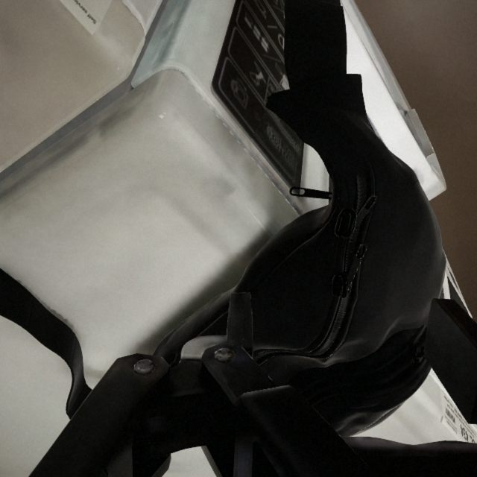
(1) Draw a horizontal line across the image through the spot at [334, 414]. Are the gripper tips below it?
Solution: No
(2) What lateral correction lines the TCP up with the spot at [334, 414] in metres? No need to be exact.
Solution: right 0.03
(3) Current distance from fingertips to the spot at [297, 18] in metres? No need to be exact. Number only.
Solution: 0.18
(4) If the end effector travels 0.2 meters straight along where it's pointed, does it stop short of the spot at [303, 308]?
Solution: No
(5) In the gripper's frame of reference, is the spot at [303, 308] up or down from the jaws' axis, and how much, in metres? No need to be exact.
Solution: down 0.04
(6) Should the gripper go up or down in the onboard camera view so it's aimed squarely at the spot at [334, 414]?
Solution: down
